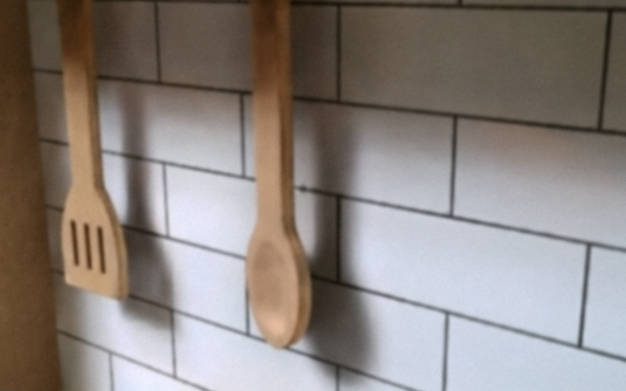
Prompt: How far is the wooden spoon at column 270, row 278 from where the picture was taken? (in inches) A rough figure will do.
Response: 13 inches

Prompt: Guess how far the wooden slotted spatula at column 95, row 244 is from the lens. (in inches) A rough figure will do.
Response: 15 inches

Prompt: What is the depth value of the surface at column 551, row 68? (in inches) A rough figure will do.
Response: 10 inches

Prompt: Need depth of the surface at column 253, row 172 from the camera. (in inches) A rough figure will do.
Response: 13 inches

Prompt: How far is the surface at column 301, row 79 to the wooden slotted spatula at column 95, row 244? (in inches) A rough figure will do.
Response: 5 inches

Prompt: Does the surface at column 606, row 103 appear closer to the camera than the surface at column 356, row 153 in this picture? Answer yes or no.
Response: yes

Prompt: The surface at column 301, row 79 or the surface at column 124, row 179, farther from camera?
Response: the surface at column 124, row 179

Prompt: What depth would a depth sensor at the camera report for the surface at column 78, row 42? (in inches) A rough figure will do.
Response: 14 inches

